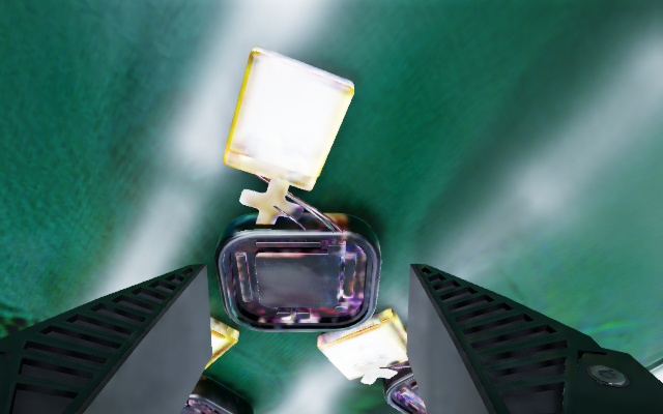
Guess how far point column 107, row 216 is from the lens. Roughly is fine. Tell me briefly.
11 cm.
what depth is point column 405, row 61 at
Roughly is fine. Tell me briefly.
Close to 9 cm.
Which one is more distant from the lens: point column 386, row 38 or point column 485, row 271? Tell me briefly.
Point column 485, row 271, by depth.
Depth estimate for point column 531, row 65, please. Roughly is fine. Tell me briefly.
Estimated at 9 cm.
